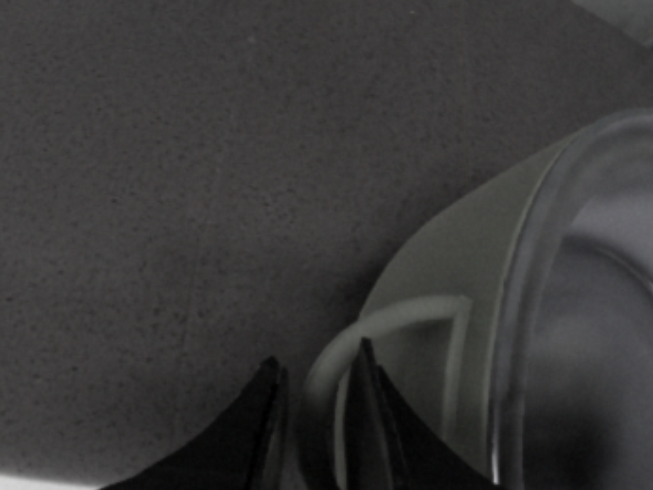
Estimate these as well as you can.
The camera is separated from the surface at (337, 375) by 11 centimetres.
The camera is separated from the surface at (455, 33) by 36 centimetres.
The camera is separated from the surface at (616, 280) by 23 centimetres.
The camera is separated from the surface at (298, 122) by 29 centimetres.
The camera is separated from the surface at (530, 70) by 37 centimetres.
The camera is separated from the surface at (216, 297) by 25 centimetres.
